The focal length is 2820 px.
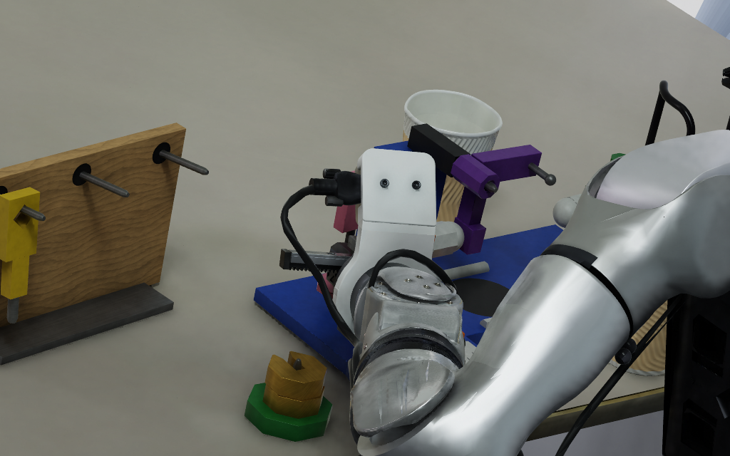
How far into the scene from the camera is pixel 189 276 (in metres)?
1.947

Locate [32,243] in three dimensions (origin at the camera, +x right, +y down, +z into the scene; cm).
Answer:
(-20.8, 1.0, 176.8)

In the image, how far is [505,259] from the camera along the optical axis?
2030mm

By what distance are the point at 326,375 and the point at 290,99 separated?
1.396ft

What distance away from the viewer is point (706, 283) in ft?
4.913

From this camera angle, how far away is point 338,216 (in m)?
1.791

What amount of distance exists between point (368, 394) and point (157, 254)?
45.5 cm

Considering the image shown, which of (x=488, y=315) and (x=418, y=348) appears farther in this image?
(x=488, y=315)

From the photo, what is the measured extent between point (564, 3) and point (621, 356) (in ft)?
3.506

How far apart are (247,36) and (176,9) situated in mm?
69

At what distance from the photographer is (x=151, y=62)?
2250 millimetres

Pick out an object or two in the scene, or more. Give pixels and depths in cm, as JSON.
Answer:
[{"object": "weight", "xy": [301, 385], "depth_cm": 177.1}]

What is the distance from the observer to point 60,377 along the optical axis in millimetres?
1796

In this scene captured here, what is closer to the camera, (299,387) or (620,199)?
(620,199)

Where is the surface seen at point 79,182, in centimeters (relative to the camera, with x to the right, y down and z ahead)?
(-18.4, -3.0, 181.8)

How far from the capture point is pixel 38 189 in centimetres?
179.2

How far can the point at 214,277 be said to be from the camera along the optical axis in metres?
1.952

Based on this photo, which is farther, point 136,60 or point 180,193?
point 136,60
